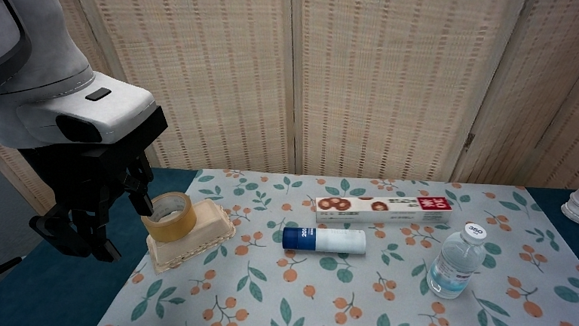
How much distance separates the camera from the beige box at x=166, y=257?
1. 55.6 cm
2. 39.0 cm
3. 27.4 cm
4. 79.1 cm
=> 1
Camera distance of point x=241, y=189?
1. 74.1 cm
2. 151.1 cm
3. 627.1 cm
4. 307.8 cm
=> 1
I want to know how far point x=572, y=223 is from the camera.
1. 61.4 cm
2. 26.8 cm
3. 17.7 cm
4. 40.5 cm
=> 1
